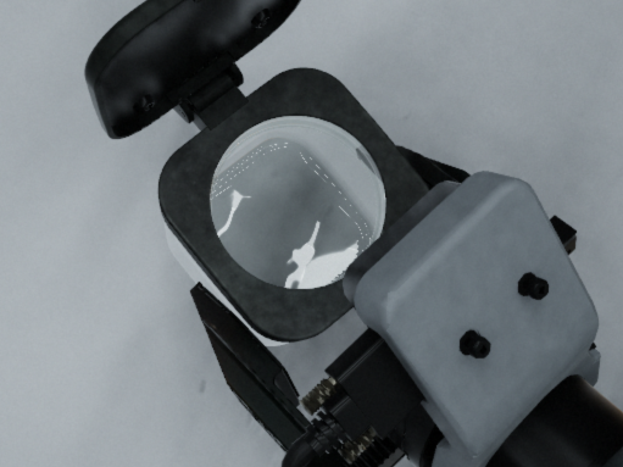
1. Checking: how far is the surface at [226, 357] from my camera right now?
28.4 cm
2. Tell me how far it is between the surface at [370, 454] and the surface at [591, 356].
7.4 cm
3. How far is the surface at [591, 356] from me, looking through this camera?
25.7 cm
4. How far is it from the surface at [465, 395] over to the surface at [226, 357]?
10.2 cm
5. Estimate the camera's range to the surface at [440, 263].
19.3 cm
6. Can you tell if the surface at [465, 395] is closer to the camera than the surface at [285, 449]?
yes
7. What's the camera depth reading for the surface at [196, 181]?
27.9 cm
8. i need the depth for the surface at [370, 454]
27.4 cm
